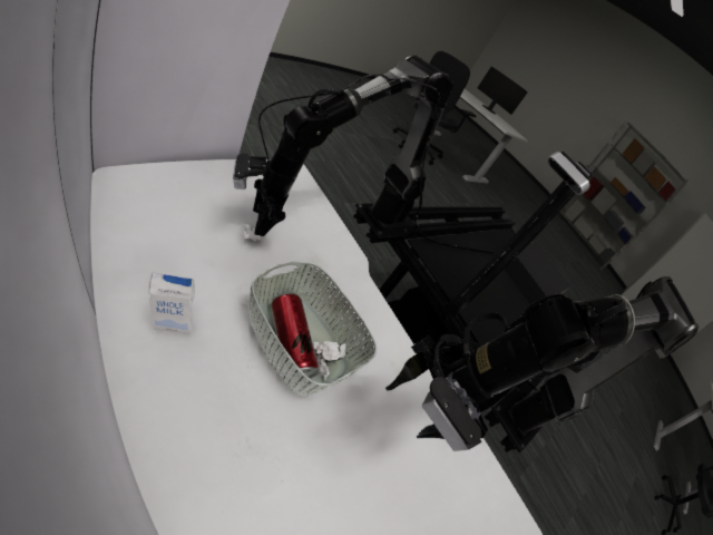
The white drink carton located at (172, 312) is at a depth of 45.0 centimeters.
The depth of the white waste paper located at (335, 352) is 54.3 centimeters.
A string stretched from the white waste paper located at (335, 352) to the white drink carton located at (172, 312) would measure 26.9 centimeters.
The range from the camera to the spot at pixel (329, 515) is 40.8 centimeters.
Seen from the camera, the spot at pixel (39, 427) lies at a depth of 10.6 centimeters.
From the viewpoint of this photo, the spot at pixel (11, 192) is 11.9 centimeters away.
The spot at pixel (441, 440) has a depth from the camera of 57.0 centimeters.
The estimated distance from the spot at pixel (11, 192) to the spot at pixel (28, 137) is 5.9 centimeters.
